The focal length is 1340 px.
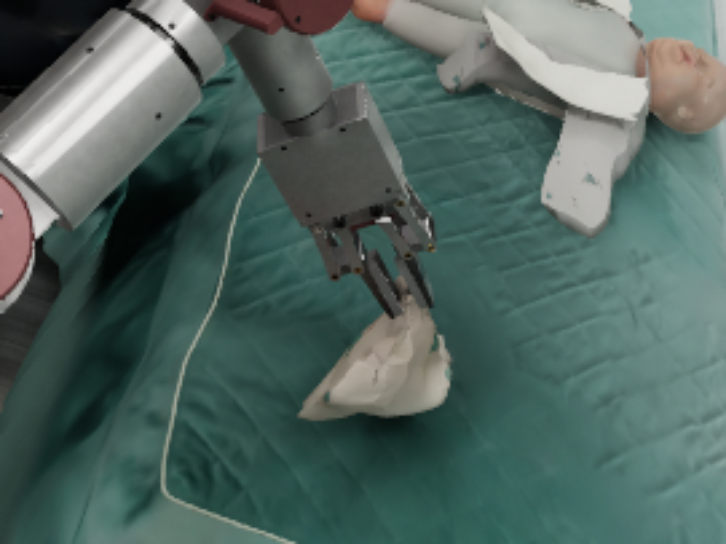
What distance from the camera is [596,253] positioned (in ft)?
4.783

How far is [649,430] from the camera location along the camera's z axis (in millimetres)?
1303

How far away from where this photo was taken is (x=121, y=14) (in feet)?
2.457

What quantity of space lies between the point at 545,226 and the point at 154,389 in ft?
1.654

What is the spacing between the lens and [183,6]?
75.3cm

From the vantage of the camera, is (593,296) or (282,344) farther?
(593,296)

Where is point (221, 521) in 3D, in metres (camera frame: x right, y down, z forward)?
(-0.110, 0.194, 1.057)

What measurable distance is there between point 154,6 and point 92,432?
0.549 m

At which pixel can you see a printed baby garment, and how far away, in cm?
(371, 371), 102.0 cm

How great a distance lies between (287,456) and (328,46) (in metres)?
0.584

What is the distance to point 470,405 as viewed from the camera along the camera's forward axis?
1237 mm

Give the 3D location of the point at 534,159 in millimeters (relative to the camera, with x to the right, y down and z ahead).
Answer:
(196, -129, 1530)

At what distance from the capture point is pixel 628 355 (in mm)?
1365

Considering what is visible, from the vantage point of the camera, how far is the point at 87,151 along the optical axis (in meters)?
0.727

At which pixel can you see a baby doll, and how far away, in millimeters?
(553, 49), 1551 millimeters

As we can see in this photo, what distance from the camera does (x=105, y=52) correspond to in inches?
29.01

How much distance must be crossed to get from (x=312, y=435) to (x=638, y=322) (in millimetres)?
430

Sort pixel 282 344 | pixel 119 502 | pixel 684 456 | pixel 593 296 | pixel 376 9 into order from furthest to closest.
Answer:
1. pixel 376 9
2. pixel 593 296
3. pixel 684 456
4. pixel 282 344
5. pixel 119 502
